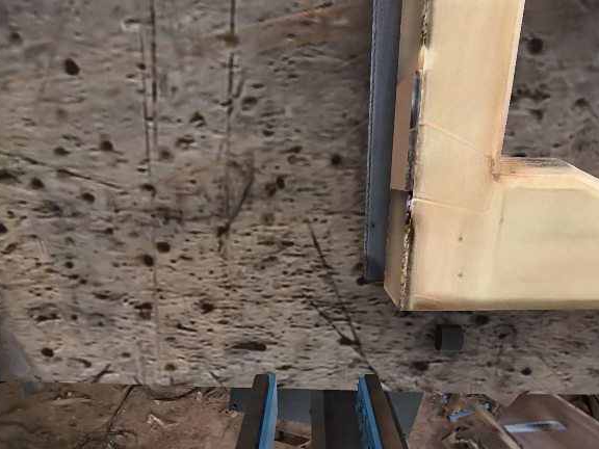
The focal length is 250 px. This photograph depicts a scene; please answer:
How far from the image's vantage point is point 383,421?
8.7cm

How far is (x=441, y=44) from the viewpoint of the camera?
0.320 ft

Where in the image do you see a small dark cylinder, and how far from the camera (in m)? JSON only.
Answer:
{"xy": [453, 339], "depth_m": 0.179}

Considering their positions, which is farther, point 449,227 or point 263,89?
point 263,89

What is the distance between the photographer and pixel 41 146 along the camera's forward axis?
6.95 inches

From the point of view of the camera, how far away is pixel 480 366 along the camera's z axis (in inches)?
7.62

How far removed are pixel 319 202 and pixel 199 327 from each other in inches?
5.31

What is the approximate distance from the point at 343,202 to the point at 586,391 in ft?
0.821

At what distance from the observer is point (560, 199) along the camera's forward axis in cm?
10.8

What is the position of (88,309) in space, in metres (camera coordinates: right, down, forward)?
(-0.161, 0.065, 0.200)

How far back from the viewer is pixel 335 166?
0.554ft

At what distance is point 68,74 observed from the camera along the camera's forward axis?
0.166 m

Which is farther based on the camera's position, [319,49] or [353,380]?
[353,380]

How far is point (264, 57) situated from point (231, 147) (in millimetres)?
59

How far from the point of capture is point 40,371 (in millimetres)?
214

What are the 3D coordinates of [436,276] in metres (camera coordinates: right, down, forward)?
(0.065, 0.025, 0.117)

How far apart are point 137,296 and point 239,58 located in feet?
0.601

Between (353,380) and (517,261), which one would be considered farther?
(353,380)
